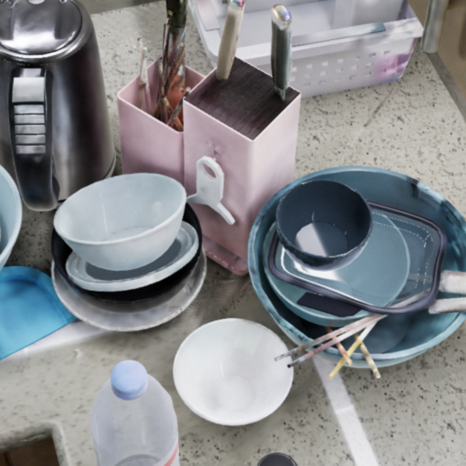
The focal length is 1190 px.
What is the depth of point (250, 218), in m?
1.361
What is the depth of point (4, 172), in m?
1.374
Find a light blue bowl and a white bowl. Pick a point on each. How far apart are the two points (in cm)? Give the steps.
Light blue bowl: pixel (100, 214), depth: about 139.0 cm
White bowl: pixel (218, 369), depth: about 132.9 cm
Difference in the image plane: about 22.1 cm
Depth difference = 139.0 - 132.9 = 6.1 cm
Total distance = sqrt(difference in the image plane^2 + depth difference^2) = sqrt(22.1^2 + 6.1^2) = 22.9 cm
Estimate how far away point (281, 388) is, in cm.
128.5
